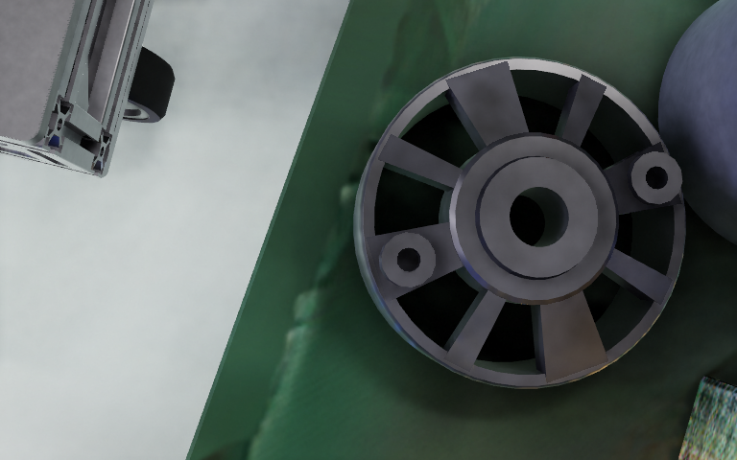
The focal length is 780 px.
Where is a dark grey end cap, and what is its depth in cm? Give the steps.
Location: (393, 257)
Opposite edges: (381, 137), (664, 307)
Apparent size = sqrt((664 - 381)**2 + (307 - 137)**2) = 330 px
Actual size ~ 7.3 cm
Depth = focal length * actual size / apparent size = 780 * 7.3 / 330 = 17.3 cm
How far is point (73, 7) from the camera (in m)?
0.37
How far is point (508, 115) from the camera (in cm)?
16.9
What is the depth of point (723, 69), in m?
0.17
